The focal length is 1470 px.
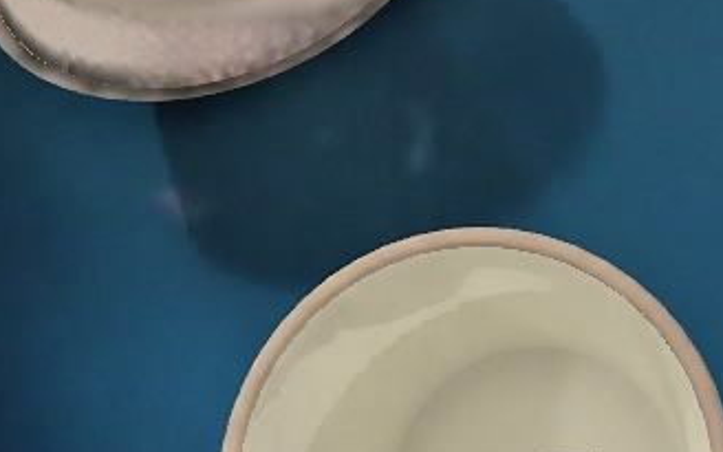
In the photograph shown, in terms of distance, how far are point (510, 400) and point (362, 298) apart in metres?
0.054

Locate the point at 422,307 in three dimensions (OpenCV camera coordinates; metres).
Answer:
(0.009, 0.012, 0.217)

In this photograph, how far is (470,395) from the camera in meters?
0.250

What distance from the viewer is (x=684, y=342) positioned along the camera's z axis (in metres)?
0.184

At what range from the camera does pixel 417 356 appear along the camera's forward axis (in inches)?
9.21

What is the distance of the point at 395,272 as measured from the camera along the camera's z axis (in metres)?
0.200

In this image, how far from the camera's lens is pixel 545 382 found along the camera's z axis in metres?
0.247

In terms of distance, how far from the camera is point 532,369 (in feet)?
0.813

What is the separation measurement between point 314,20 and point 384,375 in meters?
0.076

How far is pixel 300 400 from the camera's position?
210 mm

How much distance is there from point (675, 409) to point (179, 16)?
0.120 meters

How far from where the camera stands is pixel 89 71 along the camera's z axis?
260 mm

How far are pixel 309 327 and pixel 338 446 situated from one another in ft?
0.110

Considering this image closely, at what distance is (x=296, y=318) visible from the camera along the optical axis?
198mm

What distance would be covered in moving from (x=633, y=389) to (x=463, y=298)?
0.042 meters

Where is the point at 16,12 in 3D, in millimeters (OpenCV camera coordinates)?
(-56, -35, 247)

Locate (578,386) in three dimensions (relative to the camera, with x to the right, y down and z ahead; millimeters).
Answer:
(36, 27, 245)

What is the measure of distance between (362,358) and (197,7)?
0.290ft
